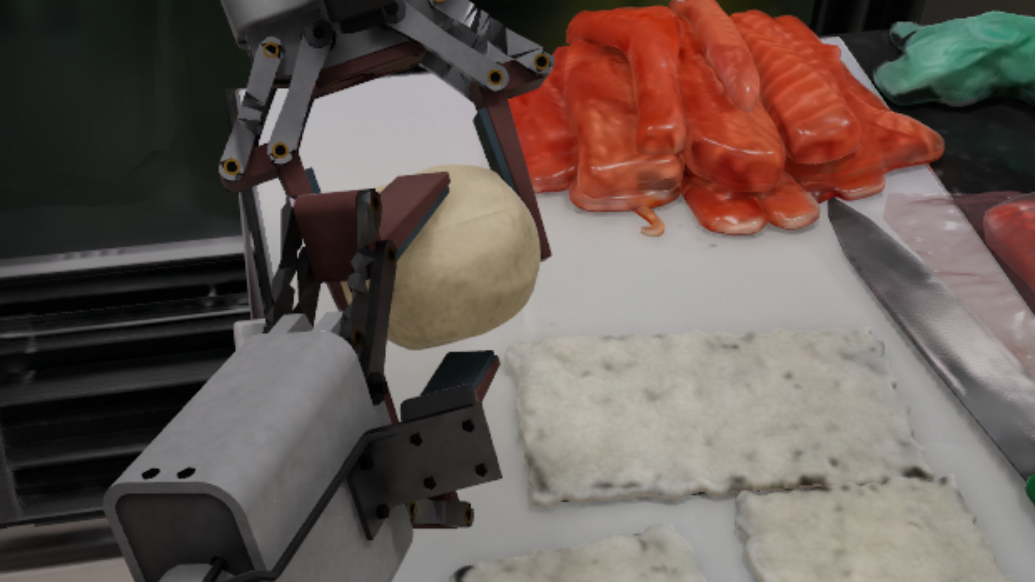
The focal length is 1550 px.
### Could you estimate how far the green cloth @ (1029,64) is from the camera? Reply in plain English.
From the viewpoint of this photo, the green cloth @ (1029,64) is 96.3 cm away.

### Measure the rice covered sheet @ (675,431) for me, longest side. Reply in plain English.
The longest side of the rice covered sheet @ (675,431) is approximately 19.2 cm.

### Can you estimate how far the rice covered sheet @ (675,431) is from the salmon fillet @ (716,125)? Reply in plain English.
The salmon fillet @ (716,125) and the rice covered sheet @ (675,431) are 21.3 cm apart.

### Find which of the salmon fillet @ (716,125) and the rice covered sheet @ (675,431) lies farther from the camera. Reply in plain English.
Between the salmon fillet @ (716,125) and the rice covered sheet @ (675,431), the more distant from the lens is the salmon fillet.

